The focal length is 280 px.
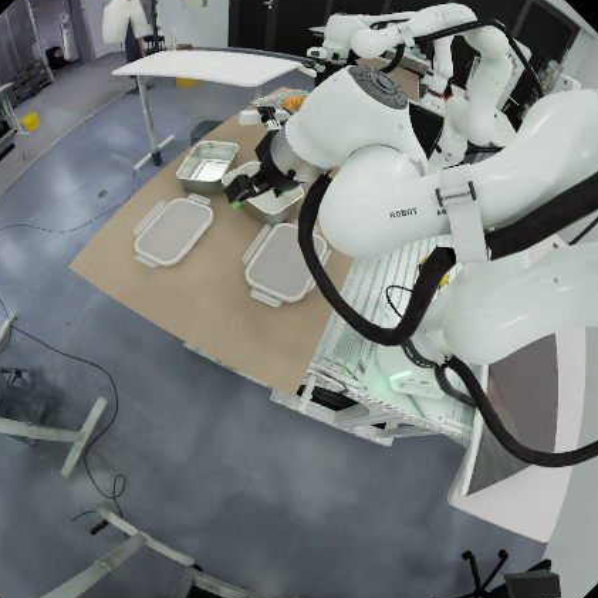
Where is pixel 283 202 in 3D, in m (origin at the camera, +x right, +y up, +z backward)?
(-0.039, 0.247, -0.699)

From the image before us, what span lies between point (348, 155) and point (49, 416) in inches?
70.66

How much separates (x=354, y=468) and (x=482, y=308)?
3.972ft

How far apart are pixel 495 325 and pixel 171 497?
141.6cm

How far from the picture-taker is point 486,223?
0.643ft

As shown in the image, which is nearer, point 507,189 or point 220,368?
point 507,189

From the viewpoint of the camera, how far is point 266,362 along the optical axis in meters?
0.51

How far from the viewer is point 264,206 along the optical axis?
2.239 feet

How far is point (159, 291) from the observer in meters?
0.54

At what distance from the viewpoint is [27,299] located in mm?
1303

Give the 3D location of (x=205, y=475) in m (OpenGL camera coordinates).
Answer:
(-0.430, -0.813, -1.089)

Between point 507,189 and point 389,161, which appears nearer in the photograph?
point 507,189

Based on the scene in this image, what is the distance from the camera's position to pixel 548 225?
143 millimetres

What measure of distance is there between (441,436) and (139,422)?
5.212 feet

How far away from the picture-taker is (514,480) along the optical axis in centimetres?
56.0

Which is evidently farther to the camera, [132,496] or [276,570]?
[132,496]

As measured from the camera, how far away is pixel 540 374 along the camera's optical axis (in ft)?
2.21
